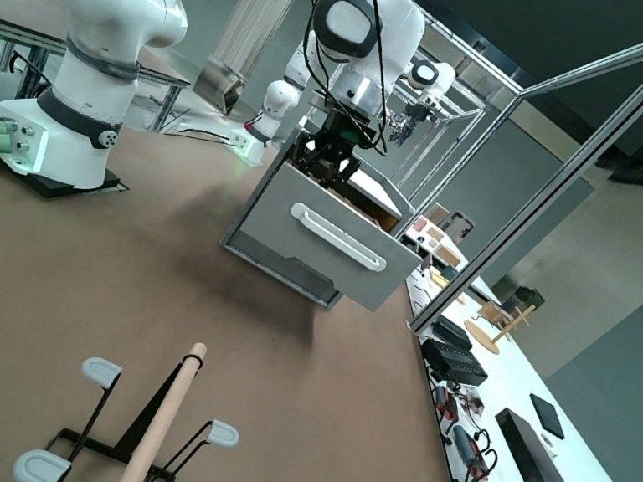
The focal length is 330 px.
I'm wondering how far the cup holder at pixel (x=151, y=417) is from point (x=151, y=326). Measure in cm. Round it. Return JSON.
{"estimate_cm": 22}

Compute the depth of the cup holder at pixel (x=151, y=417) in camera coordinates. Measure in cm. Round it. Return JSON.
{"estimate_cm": 34}

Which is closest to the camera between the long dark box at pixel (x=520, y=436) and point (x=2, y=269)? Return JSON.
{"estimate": "point (x=2, y=269)"}

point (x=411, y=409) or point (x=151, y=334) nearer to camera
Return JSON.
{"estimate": "point (x=151, y=334)"}

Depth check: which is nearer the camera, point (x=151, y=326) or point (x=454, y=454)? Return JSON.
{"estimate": "point (x=151, y=326)"}

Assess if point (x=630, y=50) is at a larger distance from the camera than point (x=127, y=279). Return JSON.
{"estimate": true}

